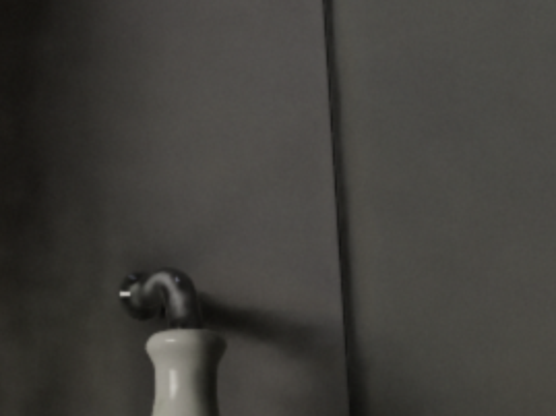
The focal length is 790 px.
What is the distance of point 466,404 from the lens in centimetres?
26.4

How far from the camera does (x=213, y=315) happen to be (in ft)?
0.721

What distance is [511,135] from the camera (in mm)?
318

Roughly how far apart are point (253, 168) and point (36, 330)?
0.278ft

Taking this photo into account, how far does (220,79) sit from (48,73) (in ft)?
0.180

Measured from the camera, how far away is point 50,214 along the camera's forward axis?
0.663 feet

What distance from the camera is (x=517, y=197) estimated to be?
1.015ft

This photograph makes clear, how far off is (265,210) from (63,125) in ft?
0.215

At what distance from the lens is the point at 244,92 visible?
0.250 metres

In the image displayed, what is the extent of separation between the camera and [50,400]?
0.614 ft

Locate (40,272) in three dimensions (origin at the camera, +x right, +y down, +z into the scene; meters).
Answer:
(-0.060, 0.016, 0.196)

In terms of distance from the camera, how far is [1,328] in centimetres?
18.6

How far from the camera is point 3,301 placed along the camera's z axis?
0.188 metres

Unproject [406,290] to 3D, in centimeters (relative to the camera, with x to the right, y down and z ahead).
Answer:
(4.1, 2.7, 26.5)

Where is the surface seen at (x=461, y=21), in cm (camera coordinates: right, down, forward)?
(7.0, -7.1, 32.2)
